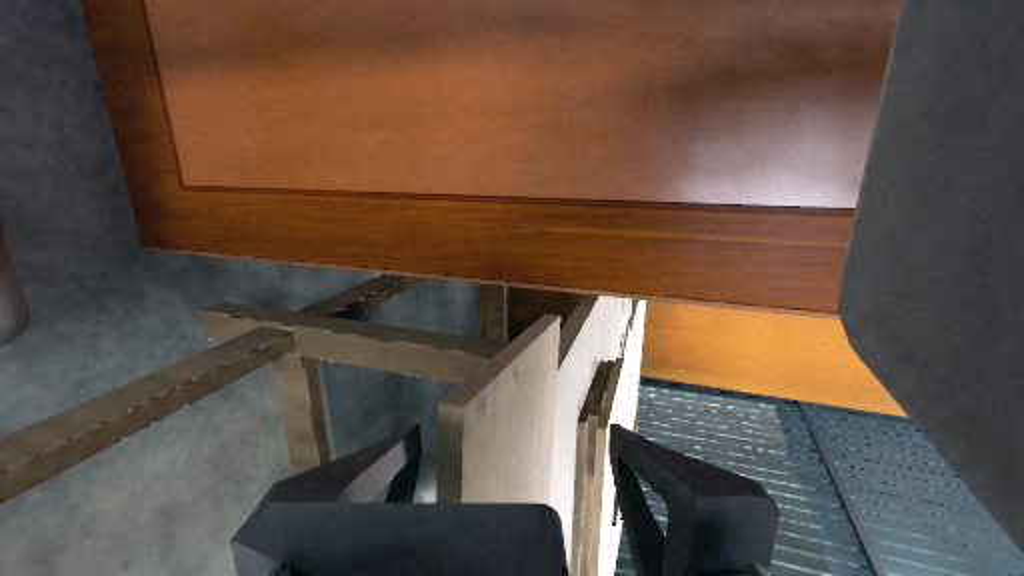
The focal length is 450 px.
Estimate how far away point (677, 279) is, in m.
0.494
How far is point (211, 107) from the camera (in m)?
0.647
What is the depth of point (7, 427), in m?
0.643
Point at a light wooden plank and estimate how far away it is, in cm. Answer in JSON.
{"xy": [579, 529], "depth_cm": 50.5}
